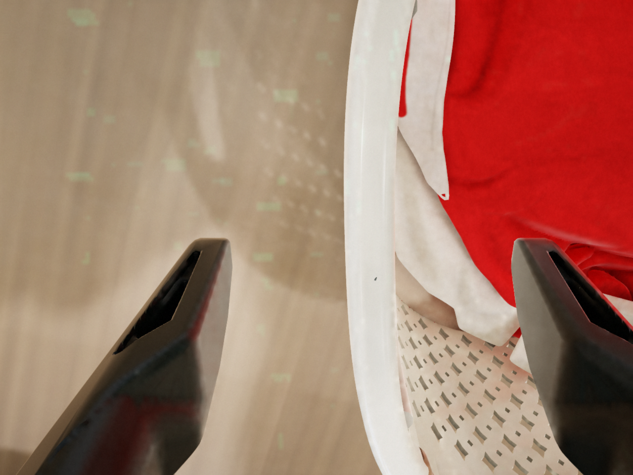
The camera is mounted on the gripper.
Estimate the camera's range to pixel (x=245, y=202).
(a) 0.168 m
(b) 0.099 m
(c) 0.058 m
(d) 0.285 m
d
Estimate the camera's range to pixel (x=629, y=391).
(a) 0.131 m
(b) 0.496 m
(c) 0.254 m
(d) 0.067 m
d
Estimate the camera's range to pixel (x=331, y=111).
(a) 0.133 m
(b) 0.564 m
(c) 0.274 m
c
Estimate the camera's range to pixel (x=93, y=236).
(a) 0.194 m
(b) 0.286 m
b
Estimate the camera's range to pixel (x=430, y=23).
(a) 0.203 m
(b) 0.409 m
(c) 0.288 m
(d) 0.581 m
a
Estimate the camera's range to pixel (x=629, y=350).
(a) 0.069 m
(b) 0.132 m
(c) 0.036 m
a
